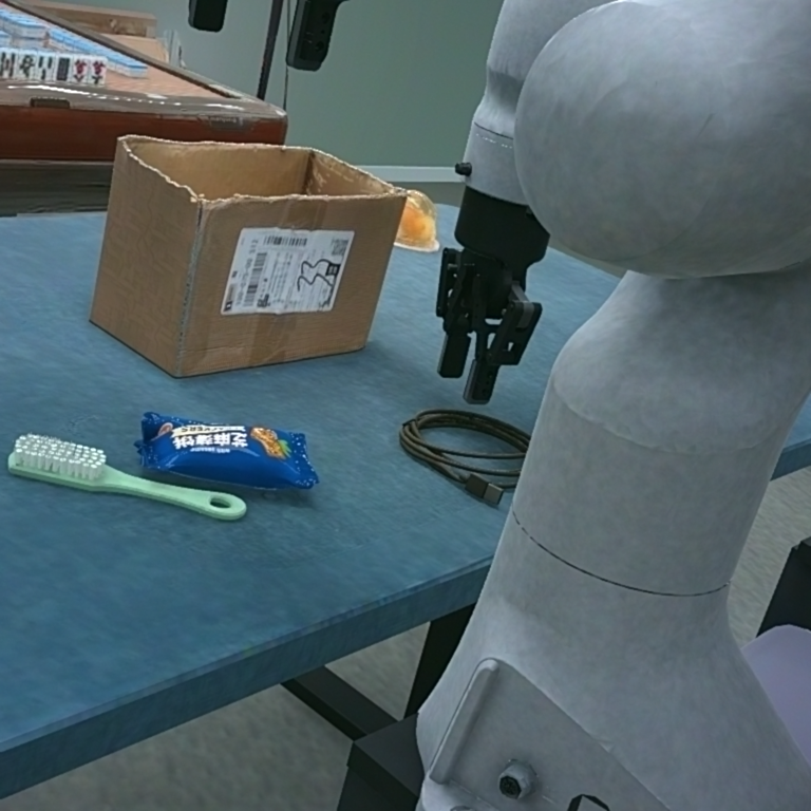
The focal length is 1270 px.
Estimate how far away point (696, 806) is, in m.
0.548
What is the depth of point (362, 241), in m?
1.120
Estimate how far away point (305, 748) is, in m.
1.851
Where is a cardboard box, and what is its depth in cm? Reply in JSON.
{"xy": [200, 213], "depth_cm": 97.9}
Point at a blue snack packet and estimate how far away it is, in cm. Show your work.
Position in the image: (195, 457)
Edges: (136, 441), (310, 464)
Apparent size = sqrt((310 - 136)^2 + (464 - 441)^2) = 176 px
Physical size: about 12.1 cm
Distance = focal length * physical size / apparent size = 1270 * 12.1 / 176 = 87.3 cm
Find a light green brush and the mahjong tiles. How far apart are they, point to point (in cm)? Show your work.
Light green brush: pixel (63, 469), depth: about 82.7 cm
Mahjong tiles: pixel (77, 69), depth: about 204.8 cm
Difference in the image plane: about 66.0 cm
Depth difference = 204.8 - 82.7 = 122.1 cm
Straight-line distance = sqrt(difference in the image plane^2 + depth difference^2) = sqrt(66.0^2 + 122.1^2) = 138.8 cm
